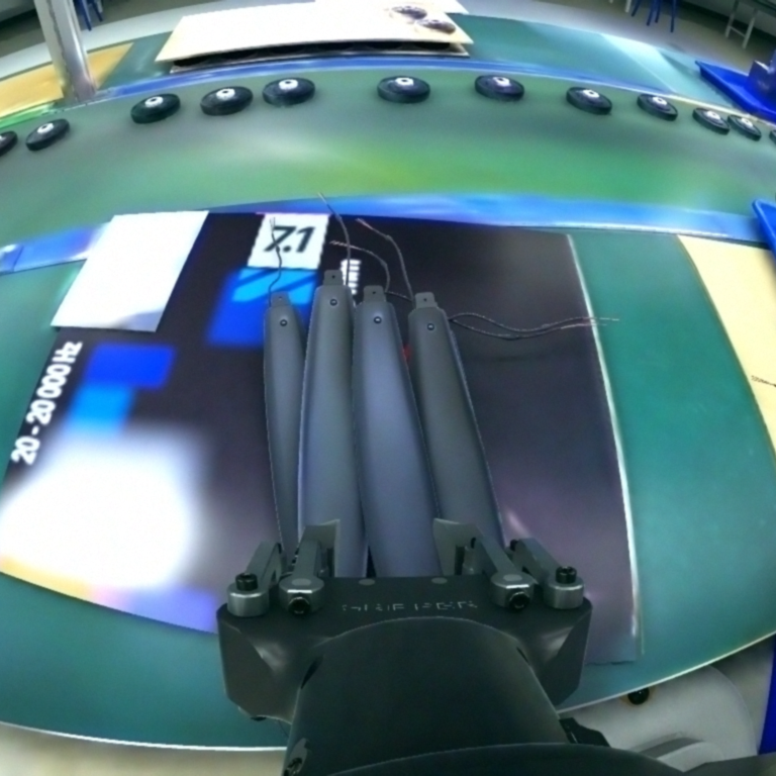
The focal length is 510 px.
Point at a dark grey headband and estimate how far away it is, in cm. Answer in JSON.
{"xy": [394, 553], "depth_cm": 25.2}
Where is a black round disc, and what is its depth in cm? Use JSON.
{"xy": [271, 92], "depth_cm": 61.9}
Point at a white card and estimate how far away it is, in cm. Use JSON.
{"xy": [115, 266], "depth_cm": 43.0}
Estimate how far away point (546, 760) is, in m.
0.033
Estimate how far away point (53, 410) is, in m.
0.345
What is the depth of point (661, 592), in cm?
27.1
